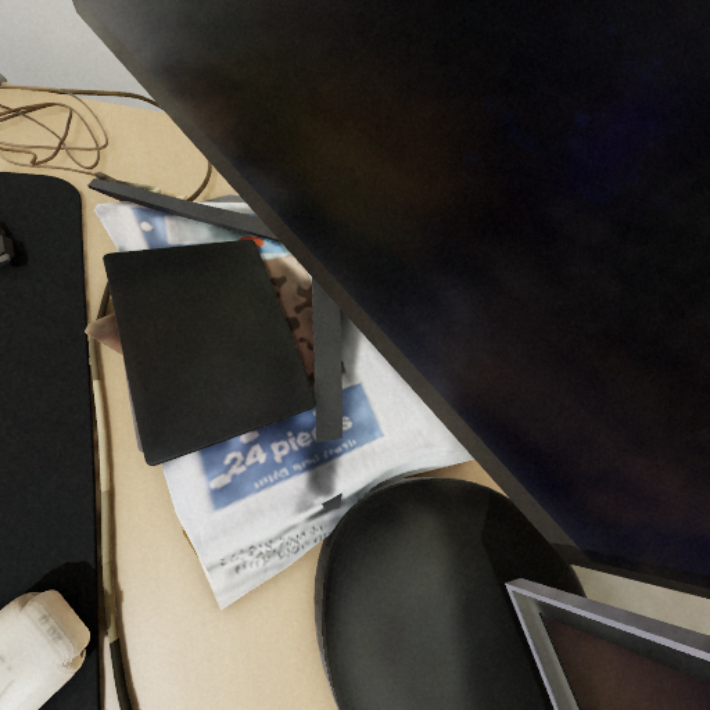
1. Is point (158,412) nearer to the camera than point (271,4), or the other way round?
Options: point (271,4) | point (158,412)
point (271,4)
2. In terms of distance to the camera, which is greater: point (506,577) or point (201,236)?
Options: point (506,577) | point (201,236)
point (201,236)
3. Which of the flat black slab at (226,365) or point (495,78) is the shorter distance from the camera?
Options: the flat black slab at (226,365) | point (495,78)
point (495,78)
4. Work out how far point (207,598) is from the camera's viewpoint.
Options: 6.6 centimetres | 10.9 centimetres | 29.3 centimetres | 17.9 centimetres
17.9 centimetres
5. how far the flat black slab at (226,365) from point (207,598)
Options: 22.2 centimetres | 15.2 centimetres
15.2 centimetres
